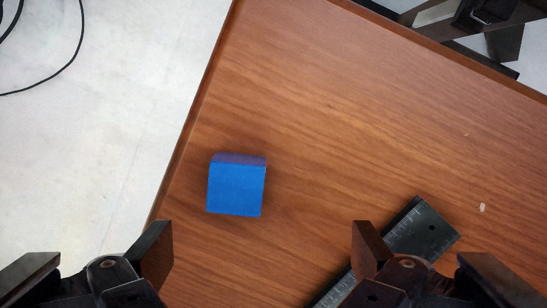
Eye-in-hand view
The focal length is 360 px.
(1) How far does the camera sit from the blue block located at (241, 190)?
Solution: Its depth is about 19.4 cm.
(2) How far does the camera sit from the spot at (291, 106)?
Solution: Its depth is about 21.5 cm.
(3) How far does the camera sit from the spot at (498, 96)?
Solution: Its depth is about 21.8 cm.
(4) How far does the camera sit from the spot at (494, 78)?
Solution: Its depth is about 21.6 cm.
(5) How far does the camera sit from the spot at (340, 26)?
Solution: Its depth is about 20.7 cm.
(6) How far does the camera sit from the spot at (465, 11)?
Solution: Its depth is about 29.6 cm.
